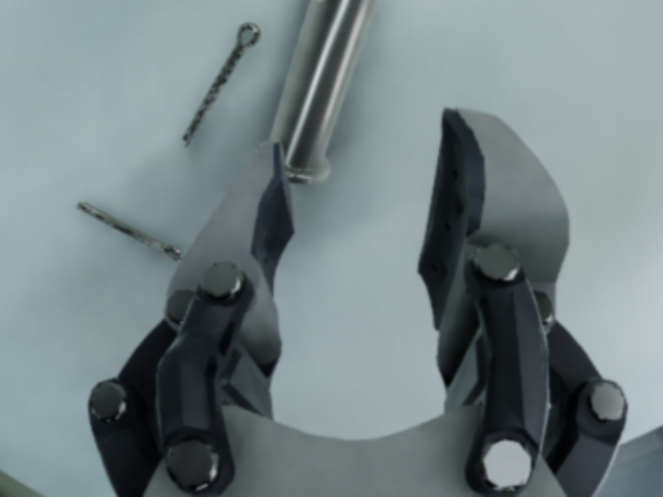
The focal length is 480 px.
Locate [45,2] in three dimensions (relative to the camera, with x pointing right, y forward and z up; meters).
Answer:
(-0.107, 0.137, 0.086)

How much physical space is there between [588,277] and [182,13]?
21.3cm

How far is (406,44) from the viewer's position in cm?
14.7

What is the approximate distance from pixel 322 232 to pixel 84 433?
29.5cm

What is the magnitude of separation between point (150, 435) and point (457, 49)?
14.3 cm

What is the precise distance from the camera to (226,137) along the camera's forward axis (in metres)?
0.172

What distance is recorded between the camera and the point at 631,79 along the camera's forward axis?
14.7cm

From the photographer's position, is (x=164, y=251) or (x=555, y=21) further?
(x=164, y=251)

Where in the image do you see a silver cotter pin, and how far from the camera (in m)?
(164, 250), 0.203 m

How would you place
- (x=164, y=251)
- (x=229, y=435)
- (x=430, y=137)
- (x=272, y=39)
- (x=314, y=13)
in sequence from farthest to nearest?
(x=164, y=251), (x=430, y=137), (x=272, y=39), (x=314, y=13), (x=229, y=435)

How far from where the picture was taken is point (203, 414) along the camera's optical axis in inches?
2.56

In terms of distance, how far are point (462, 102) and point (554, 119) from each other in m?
0.038

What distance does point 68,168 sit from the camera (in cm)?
18.2

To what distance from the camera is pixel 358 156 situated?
6.90 inches

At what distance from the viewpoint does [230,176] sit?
0.598 ft

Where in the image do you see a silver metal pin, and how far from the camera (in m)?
[324,60], 0.131 m

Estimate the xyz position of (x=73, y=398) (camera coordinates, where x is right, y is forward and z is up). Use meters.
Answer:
(-0.189, 0.304, -0.112)

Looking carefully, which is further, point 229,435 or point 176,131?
point 176,131

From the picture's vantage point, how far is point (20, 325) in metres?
0.255
